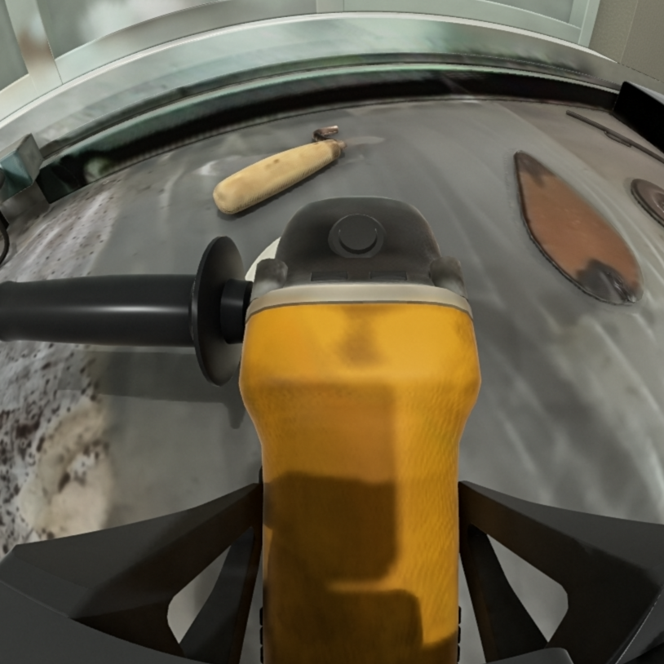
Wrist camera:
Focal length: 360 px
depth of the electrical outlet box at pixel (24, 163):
0.276m
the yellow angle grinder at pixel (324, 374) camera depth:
0.083m
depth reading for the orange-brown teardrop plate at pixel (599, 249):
0.253m
